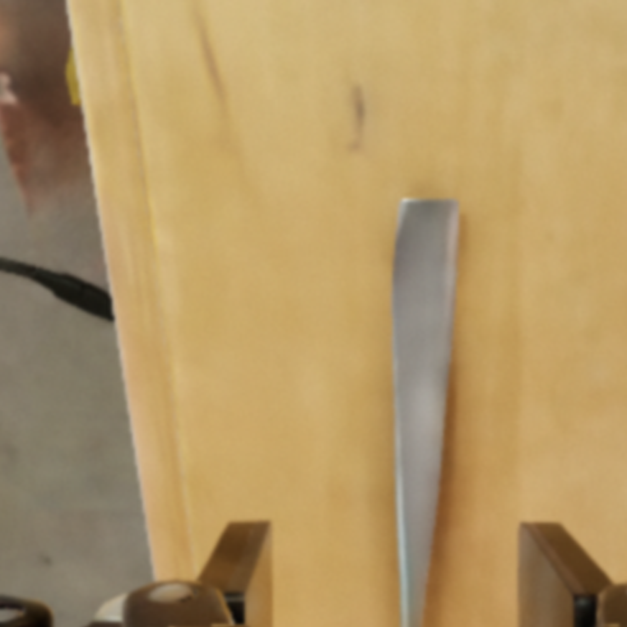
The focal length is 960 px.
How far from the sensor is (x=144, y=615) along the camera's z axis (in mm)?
105

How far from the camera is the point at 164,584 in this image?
0.12 m

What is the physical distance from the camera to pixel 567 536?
0.472 feet

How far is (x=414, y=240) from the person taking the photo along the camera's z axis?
21.8cm

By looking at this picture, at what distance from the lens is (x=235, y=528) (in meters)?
0.15

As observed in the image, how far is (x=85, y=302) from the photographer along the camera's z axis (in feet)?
3.25

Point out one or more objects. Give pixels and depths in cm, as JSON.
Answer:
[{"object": "silver utensil", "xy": [419, 396], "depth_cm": 22.9}]

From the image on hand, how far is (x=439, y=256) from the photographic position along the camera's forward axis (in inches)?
8.64

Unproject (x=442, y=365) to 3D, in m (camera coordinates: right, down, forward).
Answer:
(0.031, 0.012, 0.228)

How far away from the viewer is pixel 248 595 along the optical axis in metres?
0.12

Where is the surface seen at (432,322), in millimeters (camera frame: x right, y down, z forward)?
(28, 2, 225)
